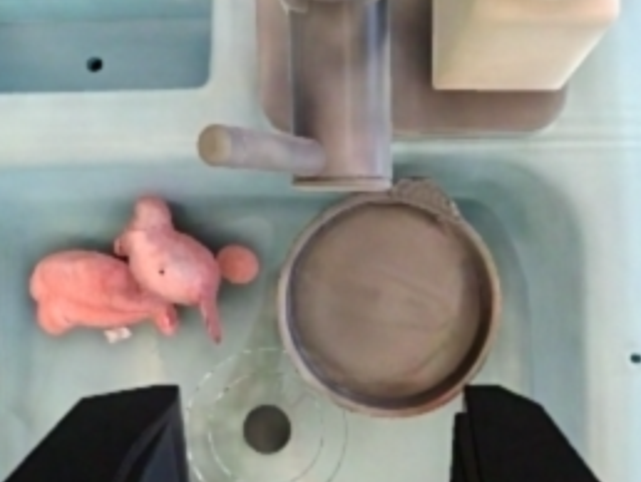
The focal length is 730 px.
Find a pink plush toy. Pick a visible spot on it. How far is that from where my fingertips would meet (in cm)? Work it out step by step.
Where the fingertips would meet: pixel (315, 470), depth: about 10.4 cm
Pink plush toy: pixel (90, 296), depth: about 25.4 cm
Forward = object depth - fingertip depth = 25.4 - 10.4 = 15.0 cm
Right of the fingertips: about -8.6 cm
Down from the fingertips: about -0.7 cm
Distance = sqrt(forward^2 + right^2 + down^2) = sqrt(15.0^2 + (-8.6)^2 + (-0.7)^2) = 17.3 cm
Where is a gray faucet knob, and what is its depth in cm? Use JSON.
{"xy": [277, 155], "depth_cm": 15.0}
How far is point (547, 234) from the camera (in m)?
0.237
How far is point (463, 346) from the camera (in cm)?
22.5
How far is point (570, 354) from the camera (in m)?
0.224
